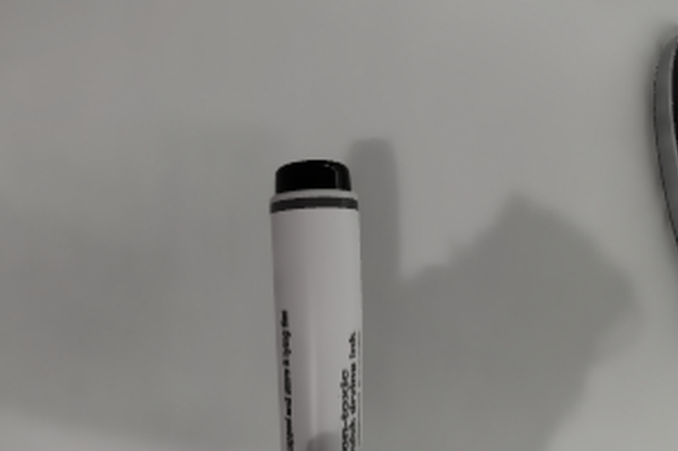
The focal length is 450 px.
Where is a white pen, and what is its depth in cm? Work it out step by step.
Location: (298, 241)
Edge pixels: (280, 425), (361, 422)
Span in the image = √((361 − 280)² + (425 − 422)²) = 81 px
Real span ≈ 1.4 cm
Depth = focal length × real span / span in the image = 450 × 1.4 / 81 = 7.8 cm
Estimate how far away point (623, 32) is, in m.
0.149
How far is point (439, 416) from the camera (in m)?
0.136
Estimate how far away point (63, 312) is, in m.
0.132
